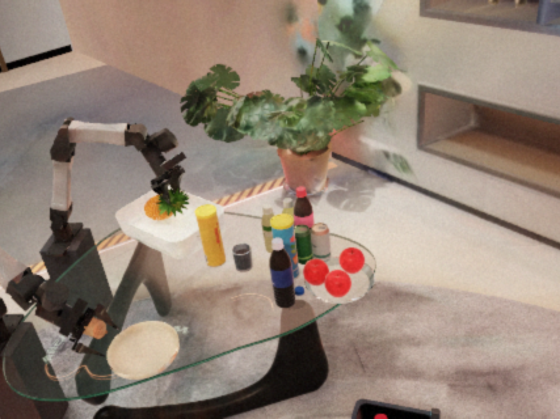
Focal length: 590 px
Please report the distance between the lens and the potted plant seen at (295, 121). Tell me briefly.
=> Close to 239 cm.
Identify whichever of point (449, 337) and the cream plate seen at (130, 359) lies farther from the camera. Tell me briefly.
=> Point (449, 337), by depth.
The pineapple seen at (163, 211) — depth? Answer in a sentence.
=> The pineapple seen at (163, 211) sits about 206 cm away.
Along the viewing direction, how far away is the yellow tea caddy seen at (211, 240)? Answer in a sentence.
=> I'd estimate 183 cm.
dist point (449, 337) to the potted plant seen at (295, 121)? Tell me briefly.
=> Looks like 101 cm.
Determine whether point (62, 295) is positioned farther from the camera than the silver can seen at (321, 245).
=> no
